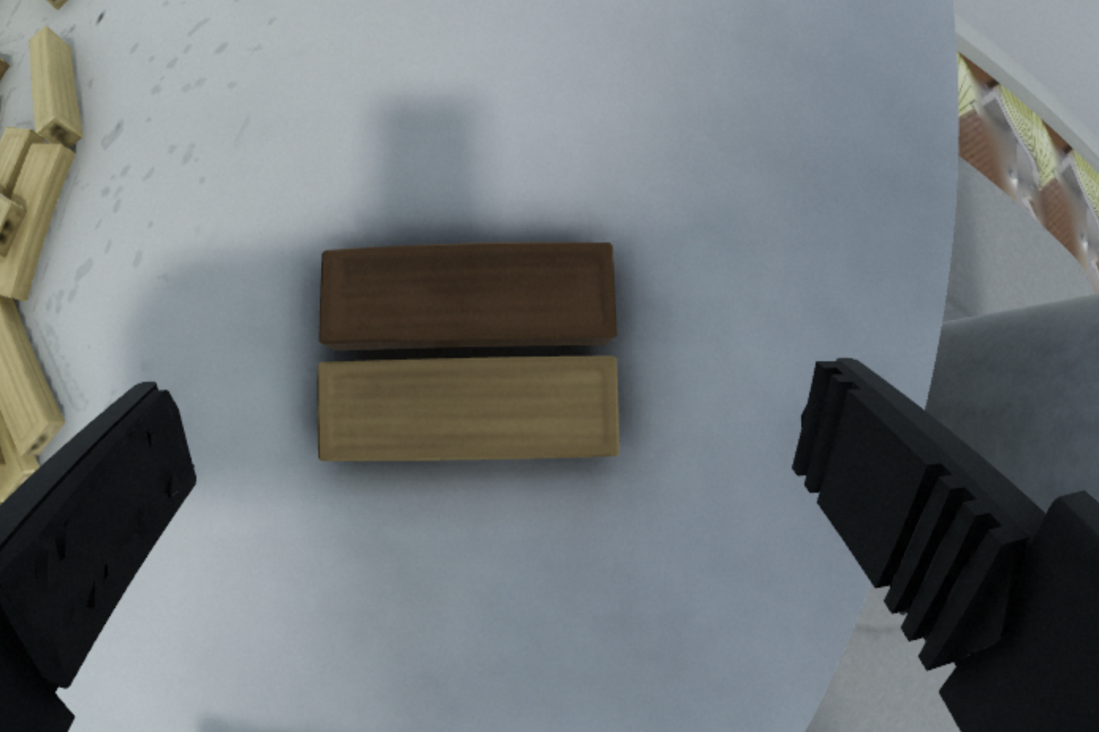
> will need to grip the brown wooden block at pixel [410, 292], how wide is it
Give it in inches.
That'd be about 0.9 in.
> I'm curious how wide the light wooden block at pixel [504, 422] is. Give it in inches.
About 0.9 in.
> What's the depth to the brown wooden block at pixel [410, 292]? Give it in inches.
Close to 4.8 in.
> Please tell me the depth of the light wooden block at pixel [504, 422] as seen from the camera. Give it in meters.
Estimated at 0.122 m.
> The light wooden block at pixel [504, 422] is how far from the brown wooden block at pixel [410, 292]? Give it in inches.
Roughly 1.4 in in a straight line.
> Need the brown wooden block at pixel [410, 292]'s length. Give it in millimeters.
Looks like 66 mm.
